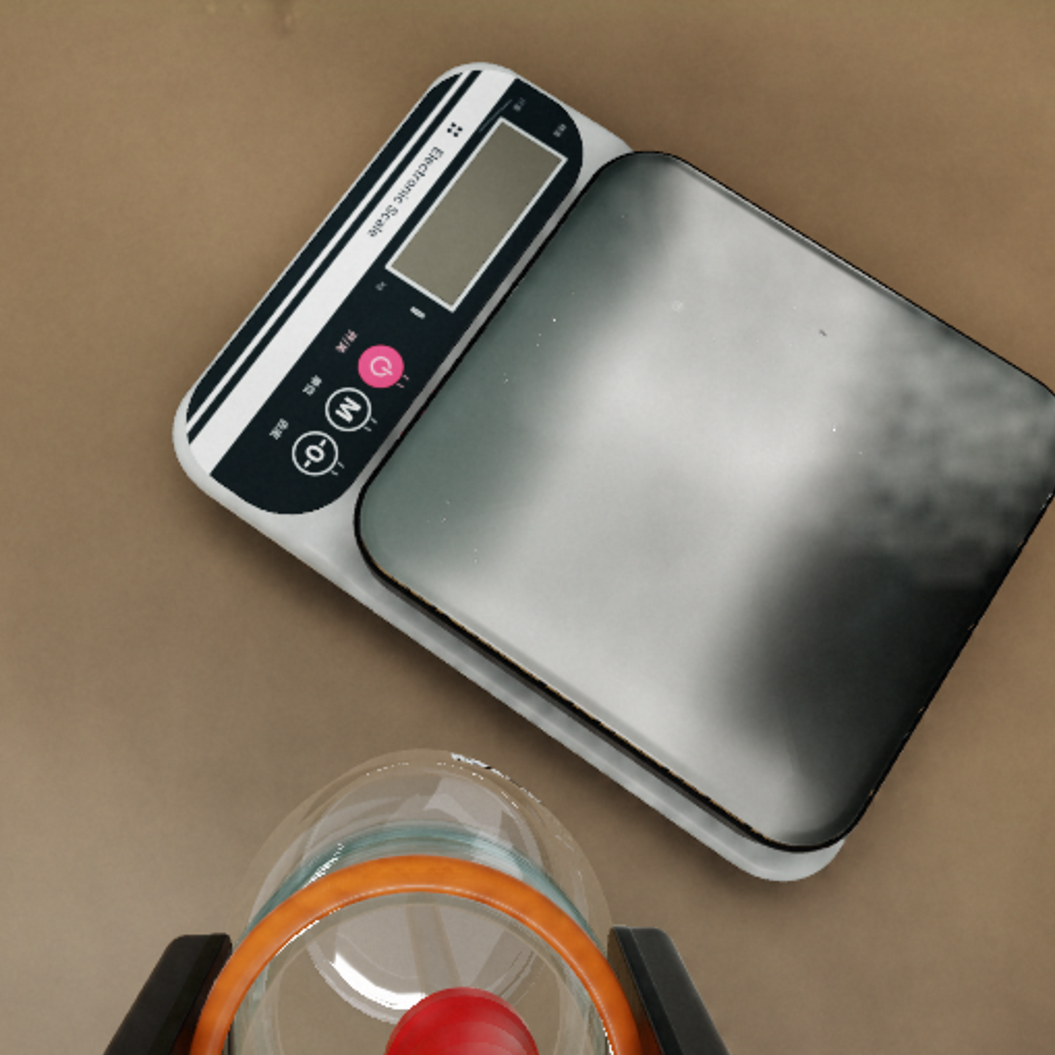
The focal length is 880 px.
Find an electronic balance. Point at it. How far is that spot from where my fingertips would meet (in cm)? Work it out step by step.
Where the fingertips would meet: at (420, 1005), depth ≈ 10.0 cm
Electronic balance: at (825, 494), depth ≈ 21.4 cm
Forward = object depth - fingertip depth = 21.4 - 10.0 = 11.4 cm
Right of the fingertips ≈ 9.6 cm
Down from the fingertips ≈ -6.9 cm
Distance = √(forward² + right² + down²) = √(11.4² + 9.6² + (-6.9)²) = 16.4 cm
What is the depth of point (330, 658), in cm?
23.8
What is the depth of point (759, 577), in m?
0.21
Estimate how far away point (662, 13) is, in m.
0.27
